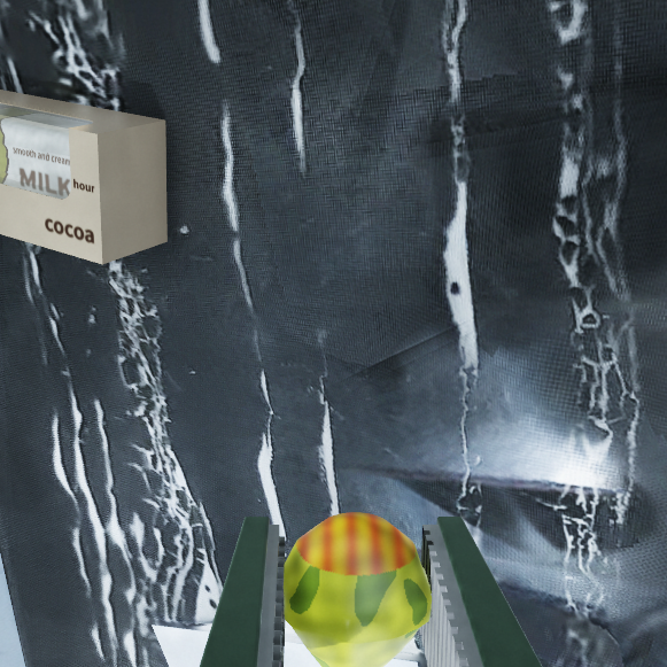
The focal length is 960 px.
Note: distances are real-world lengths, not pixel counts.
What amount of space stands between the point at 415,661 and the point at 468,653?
0.730 feet

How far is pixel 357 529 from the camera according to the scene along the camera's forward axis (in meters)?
0.17

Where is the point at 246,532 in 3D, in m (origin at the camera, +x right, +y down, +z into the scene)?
(-0.016, 0.036, 0.176)

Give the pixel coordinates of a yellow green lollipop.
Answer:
(357, 629)

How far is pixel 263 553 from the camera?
6.60 inches

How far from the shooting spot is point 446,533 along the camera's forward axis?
177mm

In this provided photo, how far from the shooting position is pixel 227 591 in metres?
0.15

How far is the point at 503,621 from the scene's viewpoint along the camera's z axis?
147mm

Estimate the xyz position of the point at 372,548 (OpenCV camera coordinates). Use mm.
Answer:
(7, 37, 166)

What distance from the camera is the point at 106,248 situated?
0.33 metres

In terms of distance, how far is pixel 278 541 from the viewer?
0.17 meters

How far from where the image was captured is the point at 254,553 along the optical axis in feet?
0.55

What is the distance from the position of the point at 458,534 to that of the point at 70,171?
210mm
